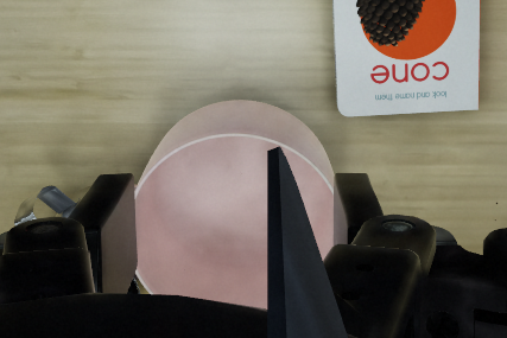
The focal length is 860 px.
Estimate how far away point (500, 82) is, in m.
0.554
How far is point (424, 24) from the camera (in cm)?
52.8
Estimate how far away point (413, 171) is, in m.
0.573
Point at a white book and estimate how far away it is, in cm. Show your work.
Pixel: (386, 63)
Opposite edges: (333, 35), (479, 29)
Size in pixels = √((479 - 333)² + (35 - 29)²) = 146 px
Actual size ≈ 8.9 cm
Distance from the camera = focal length × actual size / size in pixels = 860 × 8.9 / 146 = 52.4 cm
